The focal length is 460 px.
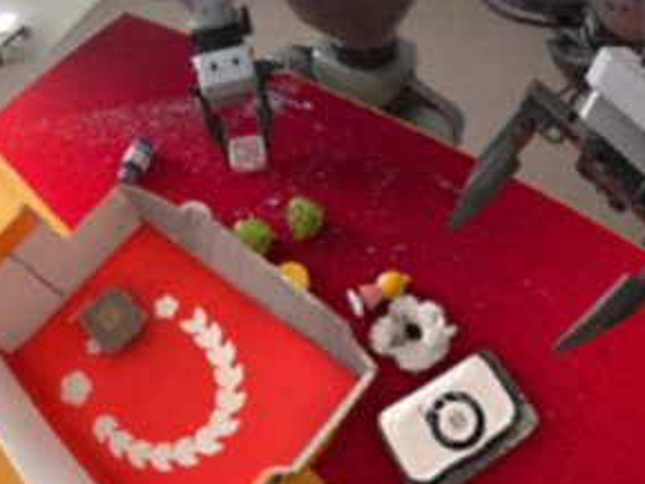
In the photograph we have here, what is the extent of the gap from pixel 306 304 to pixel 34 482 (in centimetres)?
23.8

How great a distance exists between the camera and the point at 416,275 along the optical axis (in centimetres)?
41.7

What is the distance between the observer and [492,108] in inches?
59.22

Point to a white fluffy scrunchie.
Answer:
[409,353]

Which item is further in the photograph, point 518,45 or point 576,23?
point 518,45

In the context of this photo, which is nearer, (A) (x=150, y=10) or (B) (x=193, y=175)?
(B) (x=193, y=175)

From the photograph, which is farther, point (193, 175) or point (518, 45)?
point (518, 45)

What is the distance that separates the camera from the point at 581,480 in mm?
315

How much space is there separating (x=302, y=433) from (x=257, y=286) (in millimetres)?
128

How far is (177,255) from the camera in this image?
0.428m

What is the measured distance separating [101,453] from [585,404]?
411 millimetres

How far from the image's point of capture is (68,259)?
39.7cm

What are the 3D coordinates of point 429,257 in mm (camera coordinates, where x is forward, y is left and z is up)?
(425, -100, -16)

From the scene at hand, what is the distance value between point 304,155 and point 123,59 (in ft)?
1.132

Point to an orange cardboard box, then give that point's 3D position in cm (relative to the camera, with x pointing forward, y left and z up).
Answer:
[106,456], at (33.7, 17.3, -19.0)

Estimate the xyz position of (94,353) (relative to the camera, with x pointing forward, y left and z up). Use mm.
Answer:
(383, 204, -109)

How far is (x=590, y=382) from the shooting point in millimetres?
355

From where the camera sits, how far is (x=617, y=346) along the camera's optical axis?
14.45 inches

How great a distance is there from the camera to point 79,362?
14.92 inches
